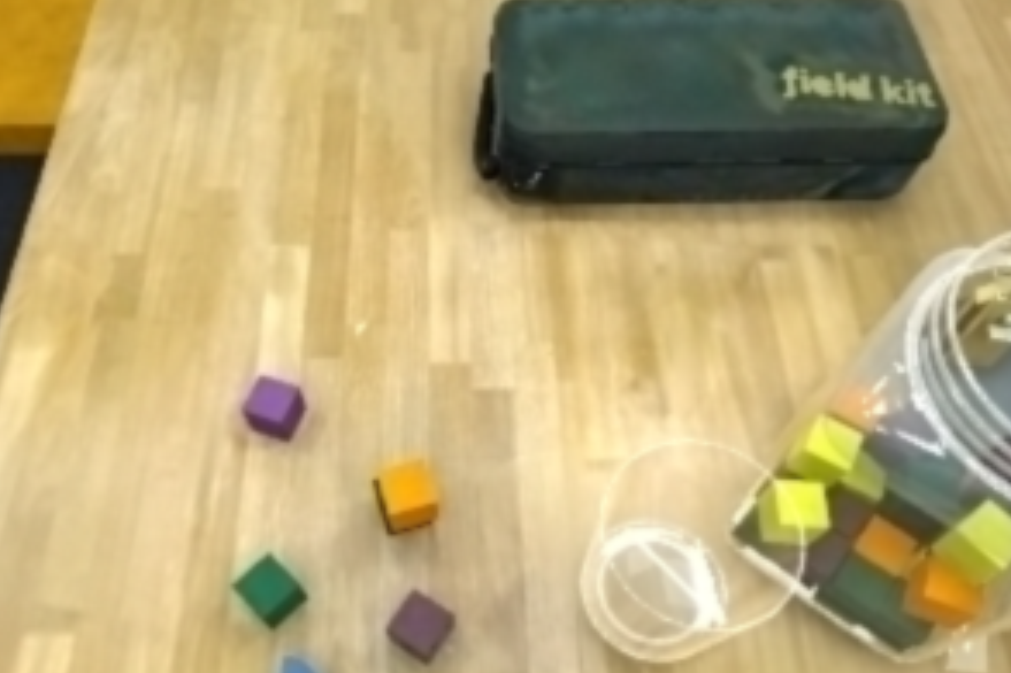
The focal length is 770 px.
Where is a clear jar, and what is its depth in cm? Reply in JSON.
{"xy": [933, 436], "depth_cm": 28.3}
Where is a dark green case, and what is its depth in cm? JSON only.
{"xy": [788, 70], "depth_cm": 50.6}
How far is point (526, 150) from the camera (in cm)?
49.5
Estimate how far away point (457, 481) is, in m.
0.453
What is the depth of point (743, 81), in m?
0.501
